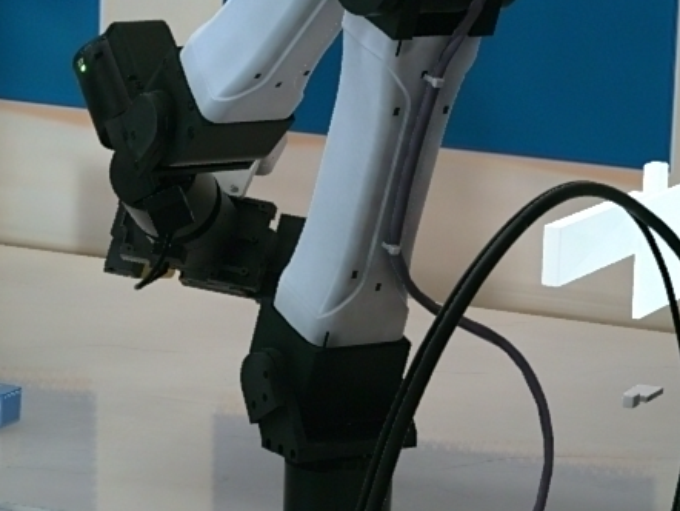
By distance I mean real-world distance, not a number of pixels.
the point at (14, 214) / the point at (640, 356) distance:
0.67 m
line length the point at (428, 165) to the point at (642, 128):
0.83 m
depth of the point at (640, 356):
2.37 m
